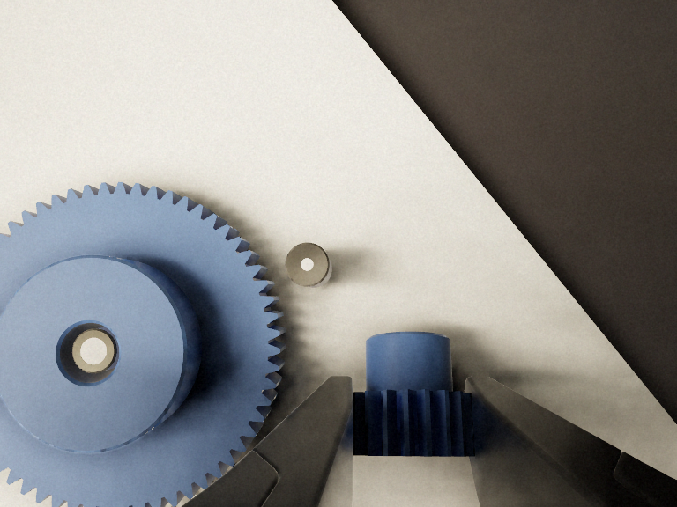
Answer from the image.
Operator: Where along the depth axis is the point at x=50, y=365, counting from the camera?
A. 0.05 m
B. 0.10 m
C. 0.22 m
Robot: B
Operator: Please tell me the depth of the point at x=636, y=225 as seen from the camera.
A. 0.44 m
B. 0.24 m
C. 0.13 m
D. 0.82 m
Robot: C
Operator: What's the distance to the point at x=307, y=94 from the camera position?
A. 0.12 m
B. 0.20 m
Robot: A
